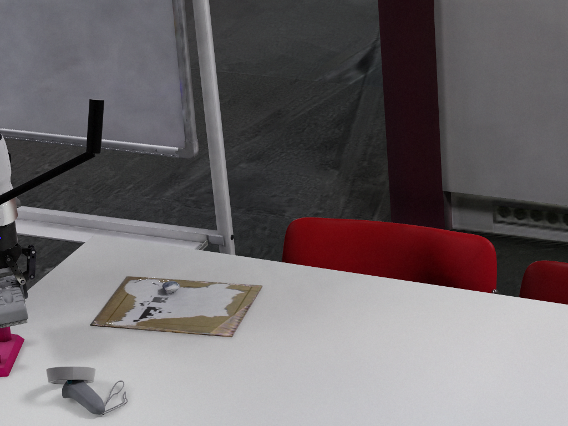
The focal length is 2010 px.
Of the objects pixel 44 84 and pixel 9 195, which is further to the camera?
pixel 44 84

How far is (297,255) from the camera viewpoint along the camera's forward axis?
423.0 centimetres

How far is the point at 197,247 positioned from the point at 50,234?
352 millimetres

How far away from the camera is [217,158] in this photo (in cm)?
426.8

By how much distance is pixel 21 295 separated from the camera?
3.77m

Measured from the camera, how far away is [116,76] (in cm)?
428.3

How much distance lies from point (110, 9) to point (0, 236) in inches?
27.94

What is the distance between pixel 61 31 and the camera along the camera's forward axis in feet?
14.10

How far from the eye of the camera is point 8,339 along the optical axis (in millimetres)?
3860

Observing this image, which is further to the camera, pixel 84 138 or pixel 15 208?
pixel 84 138

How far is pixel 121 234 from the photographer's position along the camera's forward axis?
4.45m

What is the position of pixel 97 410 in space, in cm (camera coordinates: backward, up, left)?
(-359.8, -35.3, 33.3)

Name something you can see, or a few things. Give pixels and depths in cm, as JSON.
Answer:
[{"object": "brown cardboard sheet", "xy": [171, 313], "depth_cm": 393.8}, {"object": "hand controller", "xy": [85, 393], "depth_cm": 362.3}]

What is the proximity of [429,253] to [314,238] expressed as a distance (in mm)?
245

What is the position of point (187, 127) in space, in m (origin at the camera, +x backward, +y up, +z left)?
(-4.250, 0.181, 0.204)

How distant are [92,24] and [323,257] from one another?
0.69 m

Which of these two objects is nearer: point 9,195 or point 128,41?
point 9,195

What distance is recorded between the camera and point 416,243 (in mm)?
4187
